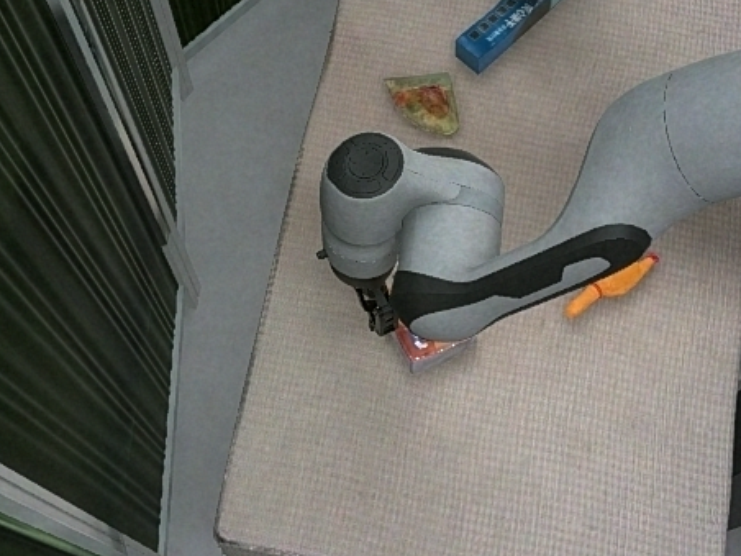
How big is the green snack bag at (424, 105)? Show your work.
True size ≈ 8.1 cm
Edge pixels: (397, 108), (455, 102)
Size in pixels = √((455 − 397)² + (108 − 102)²) = 58 px
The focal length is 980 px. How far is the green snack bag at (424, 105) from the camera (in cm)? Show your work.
Distance from the camera = focal length × true size ÷ size in pixels = 980 × 8.1 ÷ 58 = 136.9 cm
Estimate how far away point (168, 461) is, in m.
1.79
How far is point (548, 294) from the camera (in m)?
0.85
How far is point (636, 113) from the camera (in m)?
0.75
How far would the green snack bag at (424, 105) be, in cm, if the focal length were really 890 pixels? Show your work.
Distance from the camera = focal length × true size ÷ size in pixels = 890 × 8.1 ÷ 58 = 124.3 cm
